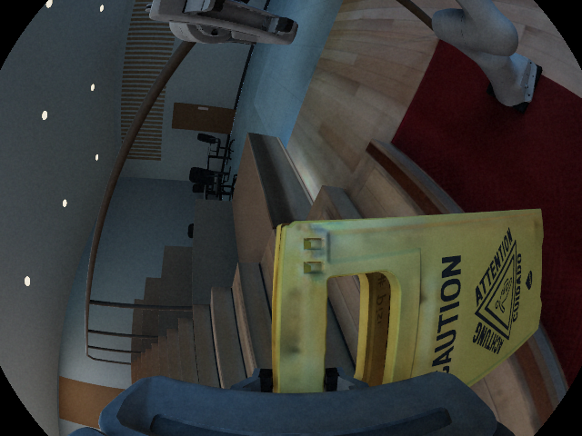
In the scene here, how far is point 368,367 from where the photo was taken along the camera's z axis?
0.207m

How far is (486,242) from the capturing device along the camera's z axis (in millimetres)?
205

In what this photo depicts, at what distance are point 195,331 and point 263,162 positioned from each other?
139.9 cm

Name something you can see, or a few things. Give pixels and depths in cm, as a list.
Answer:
- yellow caution sign [480, 287]: 19.3 cm

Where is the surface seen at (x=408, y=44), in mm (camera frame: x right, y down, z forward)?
(626, -925, 826)

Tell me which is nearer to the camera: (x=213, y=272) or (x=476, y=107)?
(x=476, y=107)

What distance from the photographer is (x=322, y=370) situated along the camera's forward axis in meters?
0.138

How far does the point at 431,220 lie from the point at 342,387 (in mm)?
160

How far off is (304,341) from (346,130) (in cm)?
144.8

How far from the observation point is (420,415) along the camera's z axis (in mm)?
67

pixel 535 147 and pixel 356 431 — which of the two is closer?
pixel 356 431

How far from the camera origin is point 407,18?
0.784 metres

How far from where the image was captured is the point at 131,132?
64.1 centimetres

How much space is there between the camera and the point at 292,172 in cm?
173.6

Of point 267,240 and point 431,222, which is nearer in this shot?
point 431,222

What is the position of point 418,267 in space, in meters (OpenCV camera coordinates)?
(0.110, 0.043, 0.169)

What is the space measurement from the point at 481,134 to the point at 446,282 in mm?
761

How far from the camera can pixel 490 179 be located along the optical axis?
1.815ft
